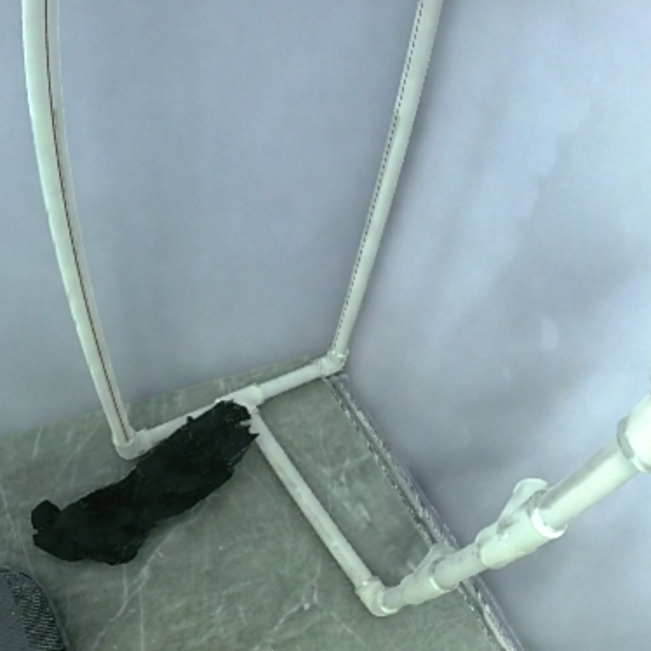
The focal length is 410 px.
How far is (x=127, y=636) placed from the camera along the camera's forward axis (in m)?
0.338

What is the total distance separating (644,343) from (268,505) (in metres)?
0.489

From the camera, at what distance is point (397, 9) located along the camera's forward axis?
1.245ft

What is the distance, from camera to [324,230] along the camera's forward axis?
565 mm

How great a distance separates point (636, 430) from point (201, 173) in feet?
1.462

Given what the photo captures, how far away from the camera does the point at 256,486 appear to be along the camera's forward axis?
53.4cm

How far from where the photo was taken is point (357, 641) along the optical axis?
1.296ft

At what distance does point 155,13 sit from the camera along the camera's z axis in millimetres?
276

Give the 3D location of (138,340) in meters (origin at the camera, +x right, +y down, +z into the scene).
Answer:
(-0.259, 0.018, 0.524)

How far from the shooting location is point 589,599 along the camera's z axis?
0.351 metres

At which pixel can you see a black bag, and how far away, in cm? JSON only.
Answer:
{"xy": [105, 519], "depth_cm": 42.5}

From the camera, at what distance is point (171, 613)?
1.232 feet

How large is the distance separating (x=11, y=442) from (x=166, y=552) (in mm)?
309

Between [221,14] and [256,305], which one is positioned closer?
[221,14]

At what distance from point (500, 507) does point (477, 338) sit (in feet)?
0.760

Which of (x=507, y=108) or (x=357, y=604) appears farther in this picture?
(x=357, y=604)

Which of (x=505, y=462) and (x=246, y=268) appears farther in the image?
(x=246, y=268)

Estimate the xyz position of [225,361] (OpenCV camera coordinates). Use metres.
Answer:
(-0.162, 0.057, 0.644)
